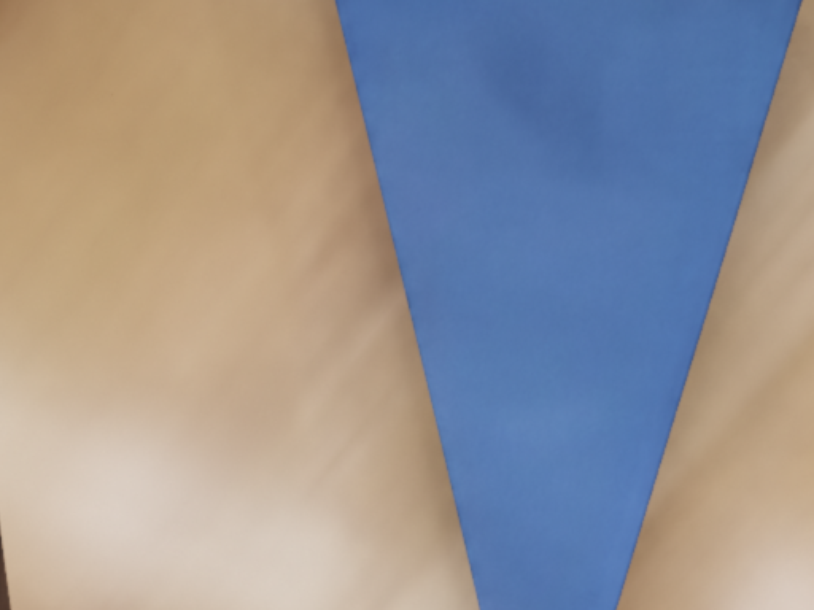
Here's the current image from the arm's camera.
To get my fingers lined up with the blue triangular block at (x=593, y=166), which way and how far do I move sideways (cm)? Answer in a sentence.

For the fingers to line up with the blue triangular block at (x=593, y=166), the hand should shift 2.2 centimetres right.

Along the approach axis, how far is the blue triangular block at (x=593, y=166) ahead of the jaws (cm)? Answer in a sentence.

To be level with the blue triangular block at (x=593, y=166), the gripper must still advance 5.9 centimetres.

